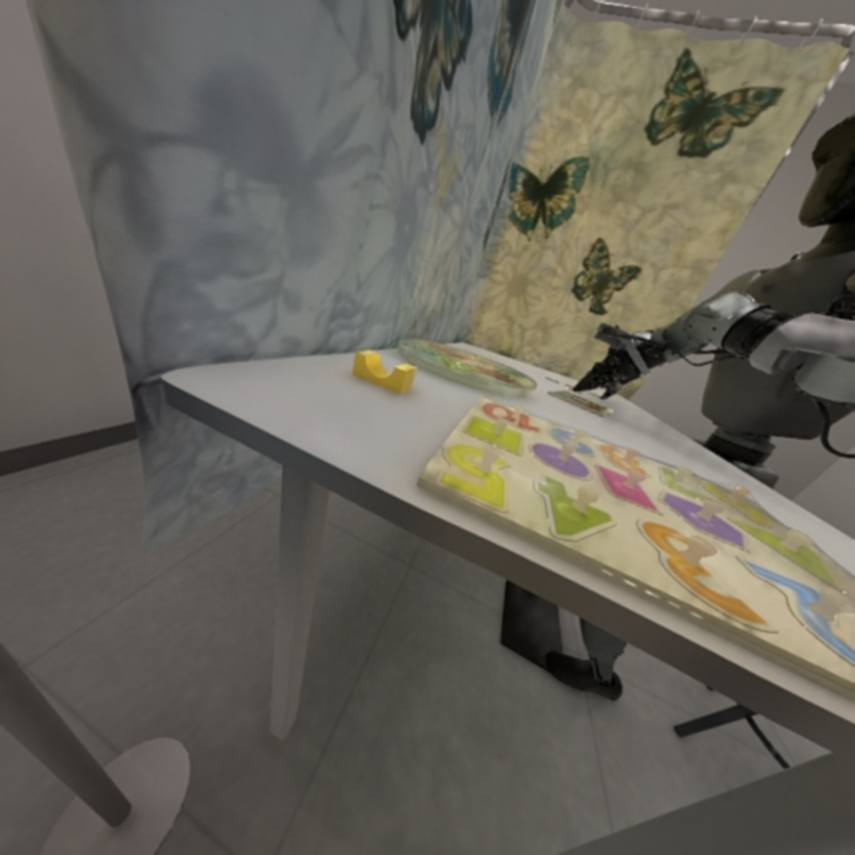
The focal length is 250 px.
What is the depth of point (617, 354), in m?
0.467
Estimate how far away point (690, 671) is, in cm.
10.9
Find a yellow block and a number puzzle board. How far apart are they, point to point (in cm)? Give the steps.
Yellow block: at (369, 365), depth ≈ 27.7 cm
Number puzzle board: at (783, 584), depth ≈ 12.9 cm
Difference across the image ≈ 28.5 cm
Depth difference = 27.7 - 12.9 = 14.8 cm
Total distance = sqrt(difference across the image^2 + depth difference^2) = sqrt(28.5^2 + 14.8^2) = 32.1 cm
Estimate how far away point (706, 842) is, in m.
0.227
